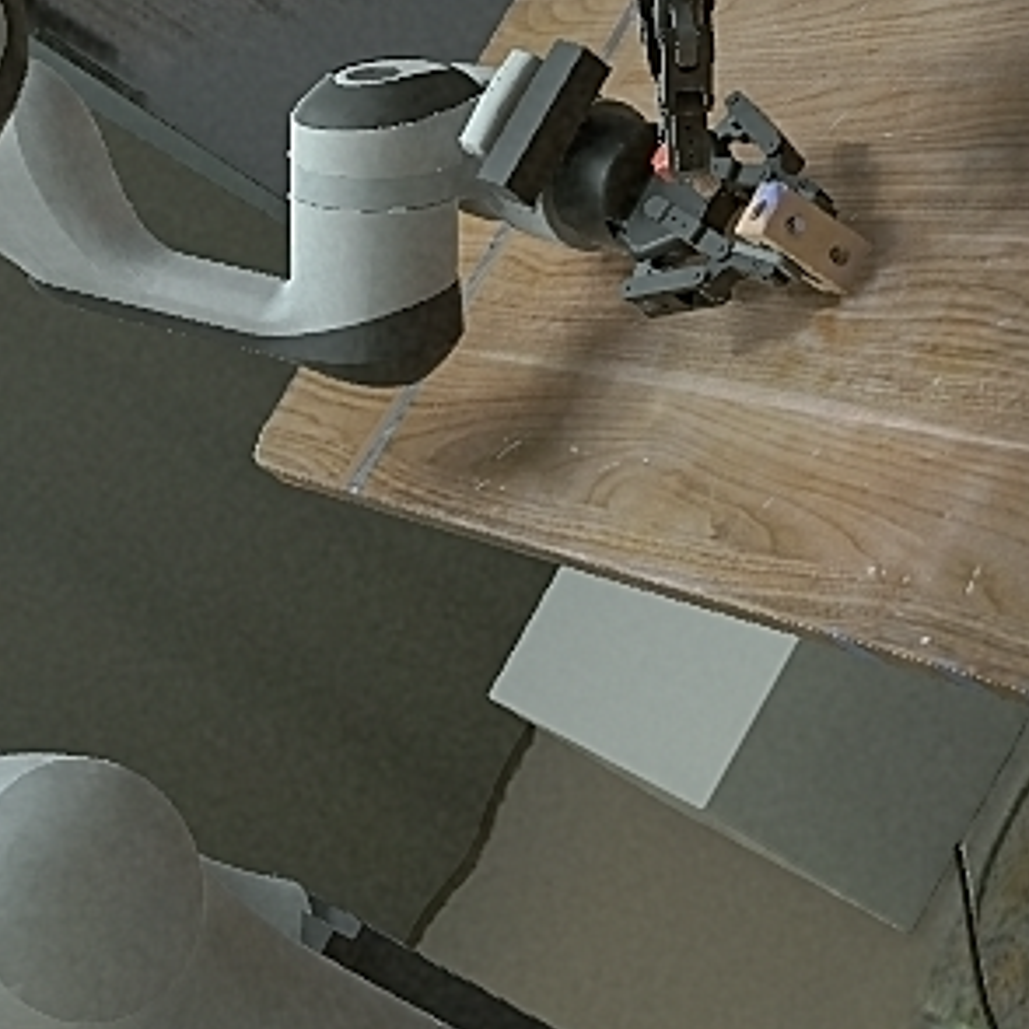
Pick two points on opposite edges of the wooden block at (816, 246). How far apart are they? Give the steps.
Actual size ≈ 6.7 cm
Edge pixels: (752, 202), (857, 274)
Size in pixels = sqrt((857 - 752)^2 + (274 - 202)^2) = 127 px
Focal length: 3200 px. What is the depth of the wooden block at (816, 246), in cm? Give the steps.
Distance = focal length * actual size / size in pixels = 3200 * 6.7 / 127 = 168.8 cm
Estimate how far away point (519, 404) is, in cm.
194.3
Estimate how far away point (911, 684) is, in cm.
284.5
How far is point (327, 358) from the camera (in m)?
1.813
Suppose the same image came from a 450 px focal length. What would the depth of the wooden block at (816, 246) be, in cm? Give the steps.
Distance = focal length * actual size / size in pixels = 450 * 6.7 / 127 = 23.7 cm
